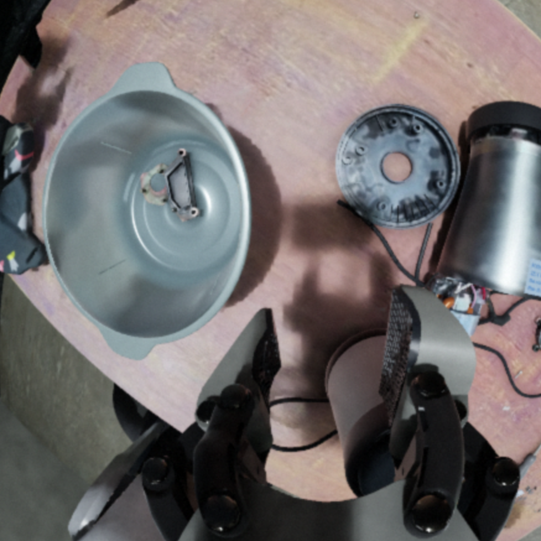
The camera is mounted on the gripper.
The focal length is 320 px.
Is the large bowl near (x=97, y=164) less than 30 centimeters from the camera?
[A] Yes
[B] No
[A] Yes
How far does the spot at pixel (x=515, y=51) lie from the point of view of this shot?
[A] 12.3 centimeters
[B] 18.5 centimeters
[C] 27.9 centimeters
[B] 18.5 centimeters
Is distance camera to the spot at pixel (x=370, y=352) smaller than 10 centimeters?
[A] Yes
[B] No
[B] No
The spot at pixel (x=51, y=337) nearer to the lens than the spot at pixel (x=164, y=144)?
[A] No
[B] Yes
[A] No
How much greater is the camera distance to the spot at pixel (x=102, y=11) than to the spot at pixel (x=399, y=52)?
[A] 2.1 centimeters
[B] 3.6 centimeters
[B] 3.6 centimeters
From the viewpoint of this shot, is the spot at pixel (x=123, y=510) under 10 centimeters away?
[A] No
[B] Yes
[A] No
